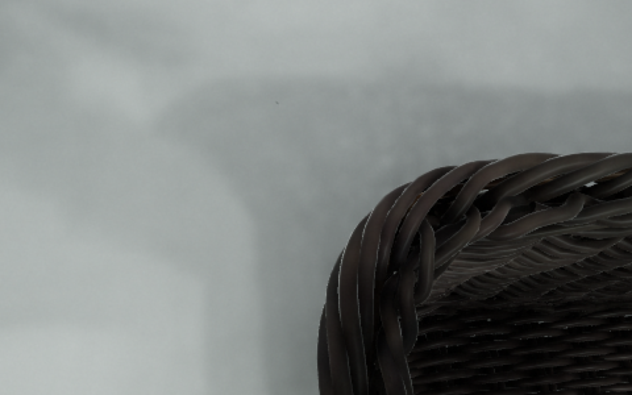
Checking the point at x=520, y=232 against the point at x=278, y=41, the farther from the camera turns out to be the point at x=278, y=41.
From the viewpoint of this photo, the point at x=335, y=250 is 0.195 metres away.
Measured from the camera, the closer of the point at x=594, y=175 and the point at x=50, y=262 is the point at x=594, y=175.
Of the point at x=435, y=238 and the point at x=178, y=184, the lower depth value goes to the point at x=435, y=238.
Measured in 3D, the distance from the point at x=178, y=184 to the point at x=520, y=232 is 0.129 metres.
